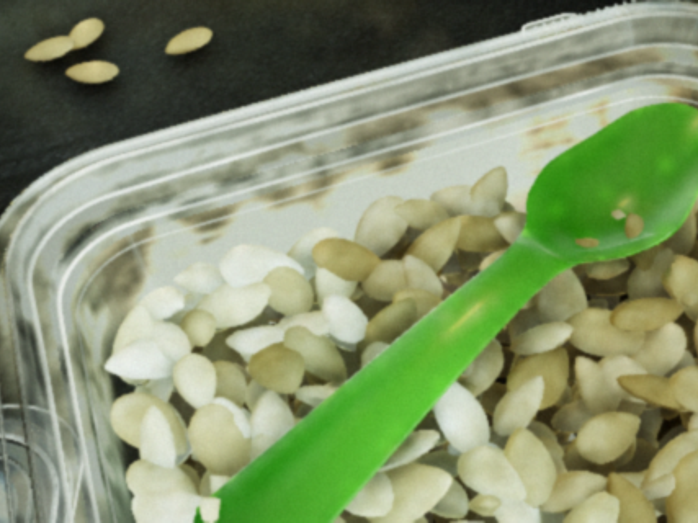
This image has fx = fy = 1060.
Operator: Is the distance from the camera to the green spoon at 656,141 smaller than the distance from the camera to the surface at 383,48? Write 1 for yes and 0 for no.
Robot: 1
Operator: Say the depth of the surface at 602,327.
Robot: 21.9 centimeters
Operator: Is the surface at 345,494 less than 30 centimeters out from the lens? Write 1 for yes and 0 for no.
Robot: 1
Operator: Say the depth of the surface at 22,15.
Robot: 40.3 centimeters
